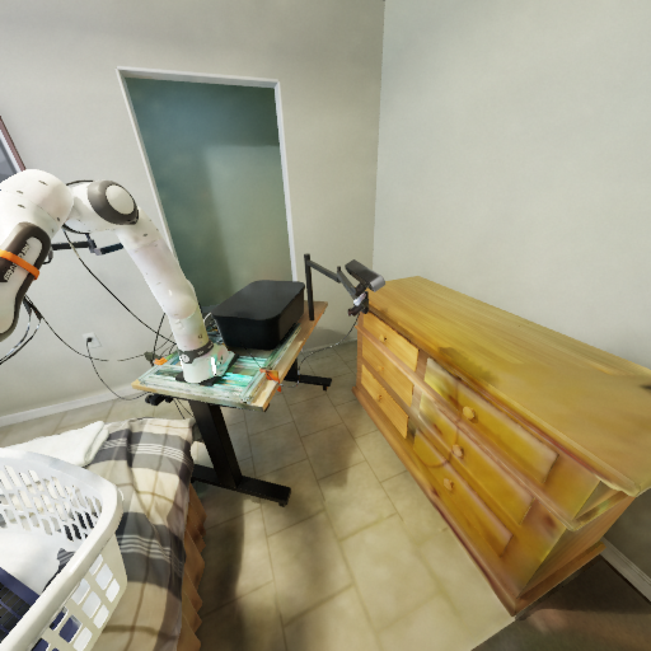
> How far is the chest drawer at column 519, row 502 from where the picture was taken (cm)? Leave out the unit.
85.2
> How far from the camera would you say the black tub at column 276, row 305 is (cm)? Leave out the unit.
131.2
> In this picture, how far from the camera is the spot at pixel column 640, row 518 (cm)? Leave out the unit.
99.5
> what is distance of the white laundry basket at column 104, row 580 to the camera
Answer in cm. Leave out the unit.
58.5
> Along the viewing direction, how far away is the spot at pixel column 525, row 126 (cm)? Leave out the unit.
109.1
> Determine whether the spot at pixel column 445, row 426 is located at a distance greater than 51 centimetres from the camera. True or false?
True
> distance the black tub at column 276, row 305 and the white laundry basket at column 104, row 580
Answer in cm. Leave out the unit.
100.9
